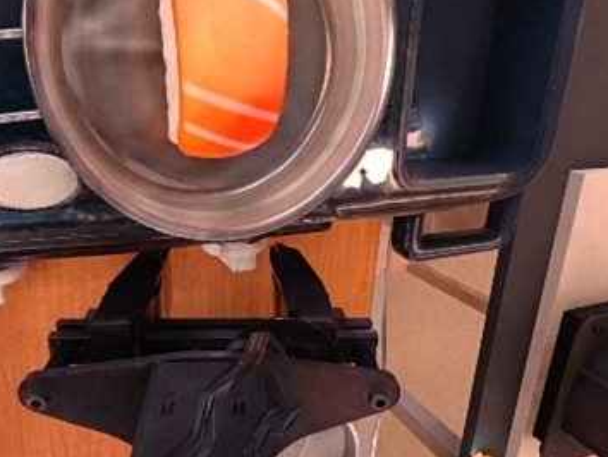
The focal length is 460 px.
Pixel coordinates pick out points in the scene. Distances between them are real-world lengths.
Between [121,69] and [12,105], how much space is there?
3.2 centimetres

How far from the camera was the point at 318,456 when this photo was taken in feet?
0.695

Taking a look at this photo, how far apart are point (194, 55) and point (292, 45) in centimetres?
4.9

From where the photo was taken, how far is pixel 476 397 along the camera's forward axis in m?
0.365

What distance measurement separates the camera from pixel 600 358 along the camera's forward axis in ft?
1.113

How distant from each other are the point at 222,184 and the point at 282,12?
0.057 meters

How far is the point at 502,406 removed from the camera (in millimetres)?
377

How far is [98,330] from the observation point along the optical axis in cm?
12.6

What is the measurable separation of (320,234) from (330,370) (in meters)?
0.118

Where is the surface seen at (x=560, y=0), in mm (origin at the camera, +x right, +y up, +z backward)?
(104, 96, -207)

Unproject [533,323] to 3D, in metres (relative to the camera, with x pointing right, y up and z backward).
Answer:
(0.160, -0.067, -0.363)

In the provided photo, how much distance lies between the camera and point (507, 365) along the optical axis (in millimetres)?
363

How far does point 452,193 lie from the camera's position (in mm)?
209

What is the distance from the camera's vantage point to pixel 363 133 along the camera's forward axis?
13.9 centimetres

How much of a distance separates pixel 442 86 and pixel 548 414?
27.5 centimetres

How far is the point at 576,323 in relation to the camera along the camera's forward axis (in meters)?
0.340

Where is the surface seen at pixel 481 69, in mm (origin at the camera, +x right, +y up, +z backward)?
(84, 78, -238)

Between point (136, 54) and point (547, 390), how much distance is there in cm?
37.4
